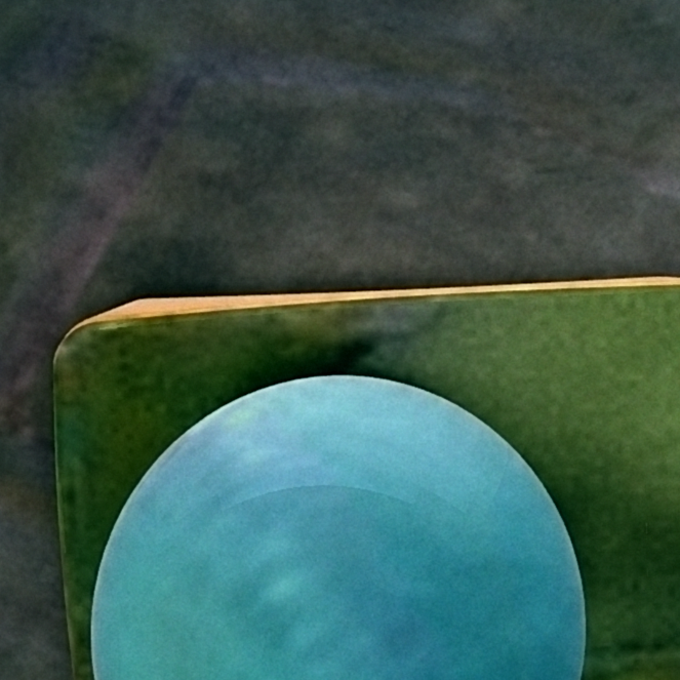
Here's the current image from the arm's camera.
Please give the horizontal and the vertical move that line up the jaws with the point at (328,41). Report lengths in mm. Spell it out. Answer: four millimetres to the left / eighty-one millimetres up
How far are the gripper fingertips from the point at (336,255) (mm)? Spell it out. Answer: seventy-eight millimetres
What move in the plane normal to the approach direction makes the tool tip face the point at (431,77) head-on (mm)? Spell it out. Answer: fifteen millimetres to the right / seventy-four millimetres up
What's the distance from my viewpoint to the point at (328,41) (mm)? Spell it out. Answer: one hundred seventy-seven millimetres
